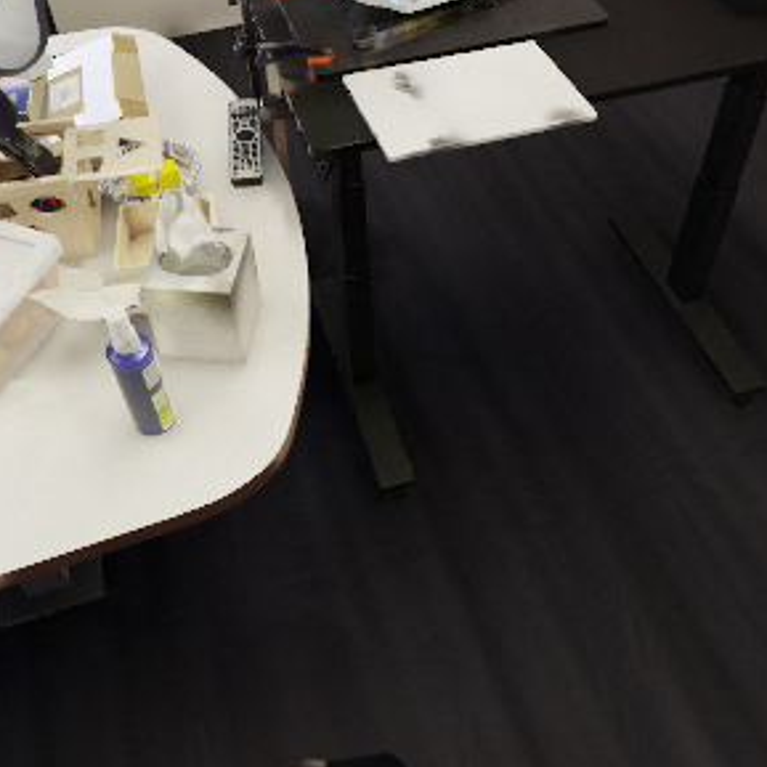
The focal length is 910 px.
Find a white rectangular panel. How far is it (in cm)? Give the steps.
Location: (457, 107)
Edges: (363, 119), (564, 79)
Size in pixels = √((564 - 363)² + (119 - 79)²) = 205 px
Real size ≈ 28.9 cm
Depth = focal length × real size / size in pixels = 910 × 28.9 / 205 = 128.3 cm
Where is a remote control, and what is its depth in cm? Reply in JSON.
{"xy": [245, 152], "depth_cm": 138.7}
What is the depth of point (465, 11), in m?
1.36
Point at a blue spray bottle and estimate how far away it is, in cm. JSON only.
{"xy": [141, 388], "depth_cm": 100.4}
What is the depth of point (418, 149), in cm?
116.0
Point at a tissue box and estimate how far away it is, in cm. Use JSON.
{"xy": [210, 317], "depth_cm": 107.8}
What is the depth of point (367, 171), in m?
2.57
